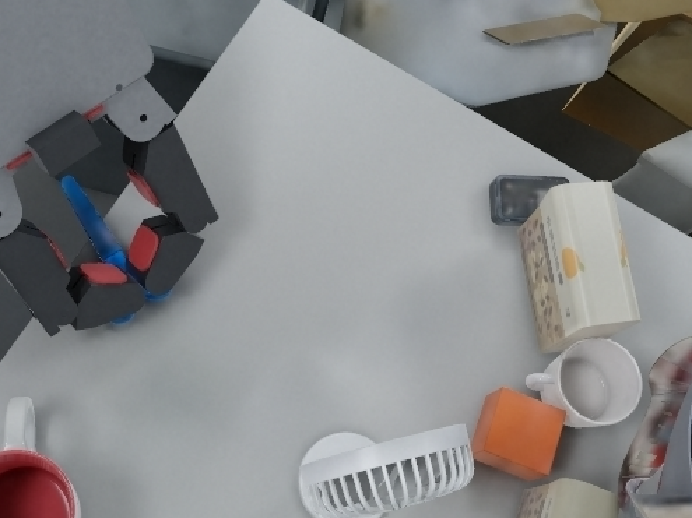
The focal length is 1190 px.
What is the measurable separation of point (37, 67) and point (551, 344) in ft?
1.452

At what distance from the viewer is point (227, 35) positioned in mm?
1402

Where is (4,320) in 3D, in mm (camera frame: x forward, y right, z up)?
(1740, -500, -90)

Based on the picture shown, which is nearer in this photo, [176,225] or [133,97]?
[133,97]

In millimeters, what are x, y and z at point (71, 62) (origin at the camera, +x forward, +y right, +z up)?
(785, -183, 132)

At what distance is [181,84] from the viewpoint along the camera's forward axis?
49.78 inches

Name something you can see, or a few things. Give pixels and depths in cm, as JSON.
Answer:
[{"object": "blue scissors", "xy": [94, 229], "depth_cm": 93.2}, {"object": "cream box", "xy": [597, 271], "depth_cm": 87.2}, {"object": "white desk fan", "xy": [348, 492], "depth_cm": 74.5}, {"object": "orange cube", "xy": [512, 440], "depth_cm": 90.4}]

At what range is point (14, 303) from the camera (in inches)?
68.82

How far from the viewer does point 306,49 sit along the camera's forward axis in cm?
101.0

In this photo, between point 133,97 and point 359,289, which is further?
point 359,289

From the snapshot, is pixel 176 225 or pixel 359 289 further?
pixel 359 289

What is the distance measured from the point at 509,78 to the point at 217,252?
56.5 centimetres

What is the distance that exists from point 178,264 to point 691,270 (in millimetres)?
430

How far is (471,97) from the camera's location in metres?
1.383

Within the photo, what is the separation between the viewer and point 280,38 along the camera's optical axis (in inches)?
39.69

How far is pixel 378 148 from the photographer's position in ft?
3.271

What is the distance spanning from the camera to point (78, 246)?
5.856ft

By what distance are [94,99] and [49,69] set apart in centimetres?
4.0
